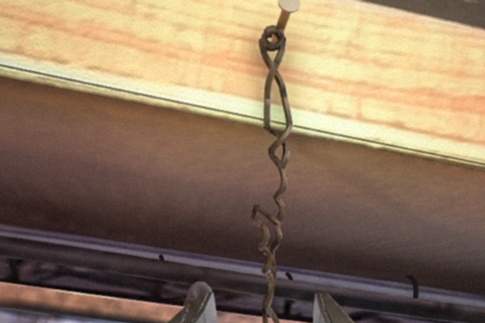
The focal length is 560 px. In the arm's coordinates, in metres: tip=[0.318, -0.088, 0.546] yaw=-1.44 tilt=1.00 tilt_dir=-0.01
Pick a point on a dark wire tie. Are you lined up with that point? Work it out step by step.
Dark wire tie: pixel (263, 46)
Going straight down, the gripper lands at: (186, 301)
Offset right in the picture ~ 0.000 m
Offset up in the picture ~ 0.066 m
Picture right, in the arm's axes = (cos(yaw), sin(yaw)) = (cos(-1.44), sin(-1.44)) = (0.130, -0.991)
Picture up, in the arm's axes = (-sin(yaw), cos(yaw)) = (0.991, 0.130)
Move = offset right * picture right + offset up * picture up = 0.000 * (0.130, -0.991) + 0.066 * (0.991, 0.130) = (0.065, 0.009) m
New position = tip + move = (0.318, -0.088) + (0.065, 0.009) = (0.383, -0.079) m
Length of the move = sqrt(0.065**2 + 0.009**2) = 0.066 m
Lined up (within 0.02 m)? 0.066 >= 0.02, so no
